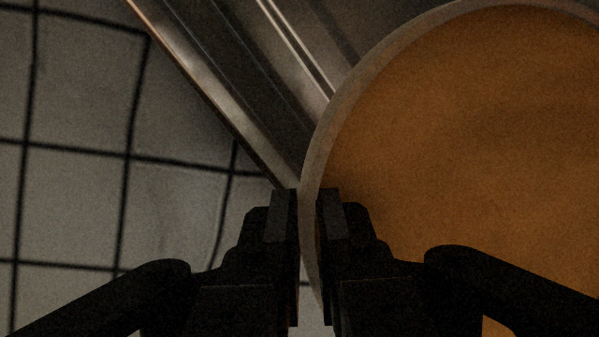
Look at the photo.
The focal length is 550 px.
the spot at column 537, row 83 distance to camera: 15.4 centimetres
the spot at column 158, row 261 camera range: 11.1 centimetres
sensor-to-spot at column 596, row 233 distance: 17.6 centimetres
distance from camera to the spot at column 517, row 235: 16.9 centimetres
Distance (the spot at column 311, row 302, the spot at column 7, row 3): 17.2 centimetres
